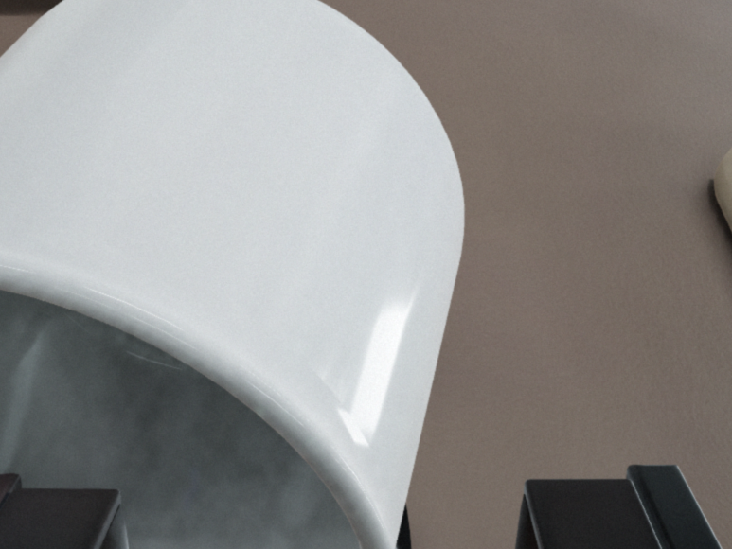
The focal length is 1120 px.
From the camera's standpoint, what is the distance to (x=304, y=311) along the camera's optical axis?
0.128 m

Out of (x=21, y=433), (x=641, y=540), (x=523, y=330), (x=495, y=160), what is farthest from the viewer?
(x=495, y=160)

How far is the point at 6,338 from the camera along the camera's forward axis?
0.199 metres

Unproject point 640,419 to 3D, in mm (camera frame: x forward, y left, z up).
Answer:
(297, -73, -39)

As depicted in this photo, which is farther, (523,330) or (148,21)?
(523,330)

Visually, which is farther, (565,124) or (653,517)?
(565,124)

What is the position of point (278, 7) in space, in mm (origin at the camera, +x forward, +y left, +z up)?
(168, 13, 40)

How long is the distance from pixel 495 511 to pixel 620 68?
23.6cm

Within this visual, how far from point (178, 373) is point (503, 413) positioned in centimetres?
8.8

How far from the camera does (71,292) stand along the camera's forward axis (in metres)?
0.110

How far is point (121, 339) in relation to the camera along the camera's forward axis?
0.720ft

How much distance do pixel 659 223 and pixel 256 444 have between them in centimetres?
20.8

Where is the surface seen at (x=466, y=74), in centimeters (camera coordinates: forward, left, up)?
(36.7, -3.3, 6.6)

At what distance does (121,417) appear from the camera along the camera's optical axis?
0.208 metres

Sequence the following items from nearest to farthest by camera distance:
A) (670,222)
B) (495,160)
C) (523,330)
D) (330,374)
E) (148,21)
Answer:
1. (330,374)
2. (148,21)
3. (523,330)
4. (495,160)
5. (670,222)

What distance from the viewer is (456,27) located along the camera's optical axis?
1.259ft

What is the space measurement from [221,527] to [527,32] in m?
0.270

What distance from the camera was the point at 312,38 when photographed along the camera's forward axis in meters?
0.165

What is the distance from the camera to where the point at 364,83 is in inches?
6.53

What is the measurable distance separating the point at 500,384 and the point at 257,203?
0.155 metres

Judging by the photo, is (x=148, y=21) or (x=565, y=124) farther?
(x=565, y=124)

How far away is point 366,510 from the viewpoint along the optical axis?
0.397 feet

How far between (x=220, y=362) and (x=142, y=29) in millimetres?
64
